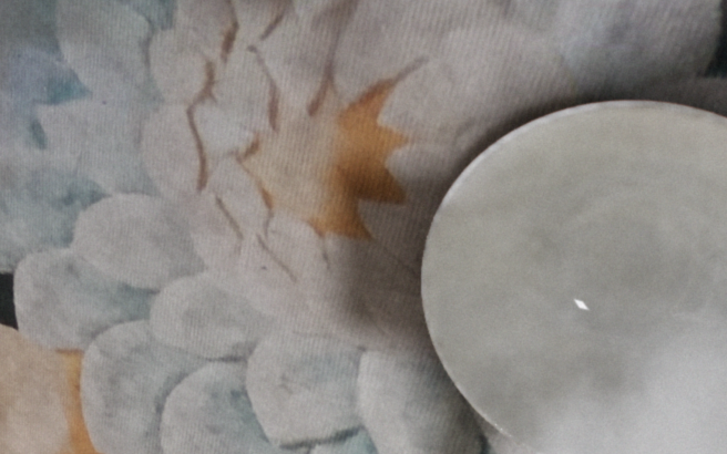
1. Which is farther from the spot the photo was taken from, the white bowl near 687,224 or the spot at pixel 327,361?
spot at pixel 327,361
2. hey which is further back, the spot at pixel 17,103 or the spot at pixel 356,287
spot at pixel 17,103
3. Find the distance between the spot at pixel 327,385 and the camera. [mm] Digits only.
293
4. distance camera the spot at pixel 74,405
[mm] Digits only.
368
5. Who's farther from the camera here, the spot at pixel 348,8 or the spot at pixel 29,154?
spot at pixel 29,154
